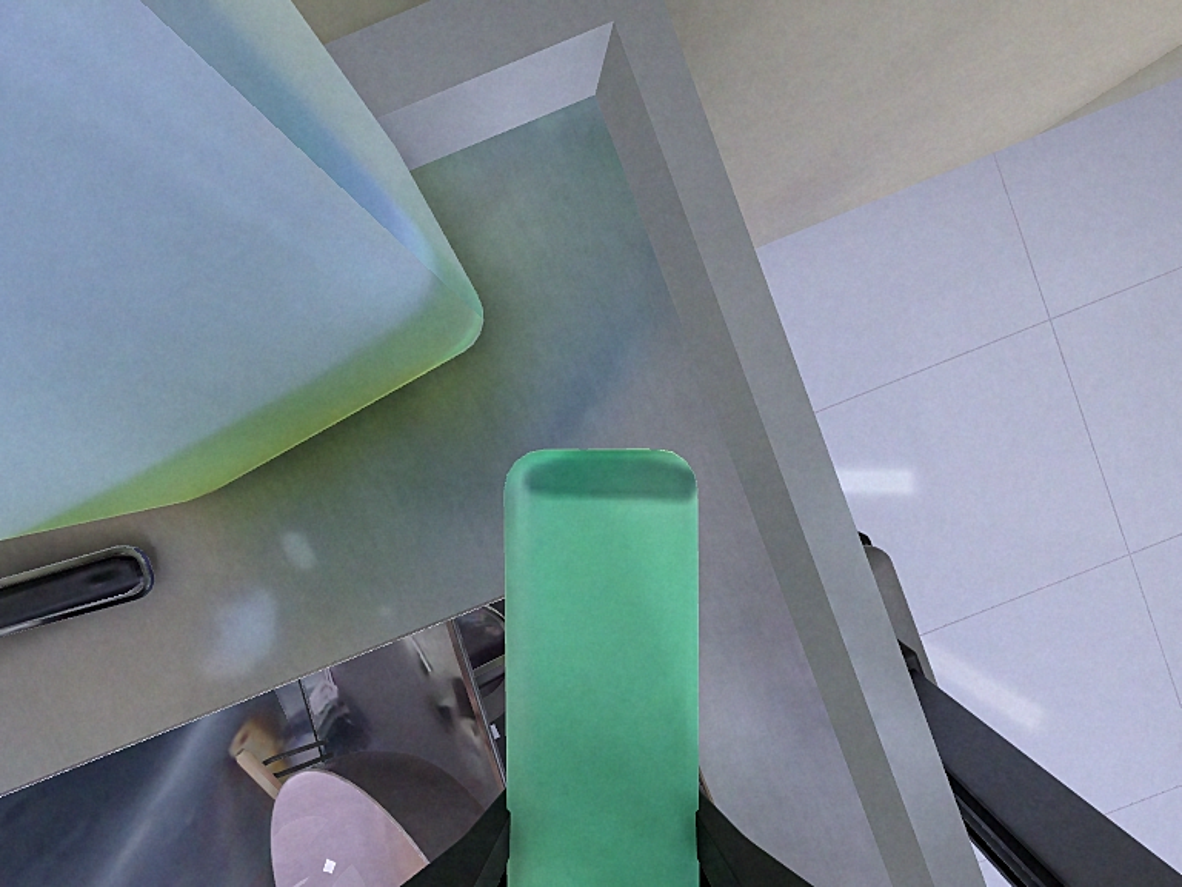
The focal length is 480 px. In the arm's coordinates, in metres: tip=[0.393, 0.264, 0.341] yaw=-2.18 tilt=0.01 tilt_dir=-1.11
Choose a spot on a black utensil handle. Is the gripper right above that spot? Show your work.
Black utensil handle: at (119, 582)
Going straight down, the gripper lands at: (591, 507)
Offset right in the picture: about -0.239 m
Offset up in the picture: about 0.019 m, ignoring height (the point only appears below the landing spot because of the viewpoint)
Picture right, in the arm's axes = (cos(yaw), sin(yaw)) = (cos(-2.18), sin(-2.18)) = (-0.572, -0.820)
Picture up, in the arm's axes = (-sin(yaw), cos(yaw)) = (0.820, -0.572)
Move = offset right * picture right + offset up * picture up = -0.239 * (-0.572, -0.820) + 0.019 * (0.820, -0.572) = (0.152, 0.185) m
New position = tip + move = (0.393, 0.264) + (0.152, 0.185) = (0.545, 0.449) m
Length of the move = sqrt(0.152^2 + 0.185^2) = 0.239 m
Lined up (within 0.02 m)? 0.239 >= 0.02, so no
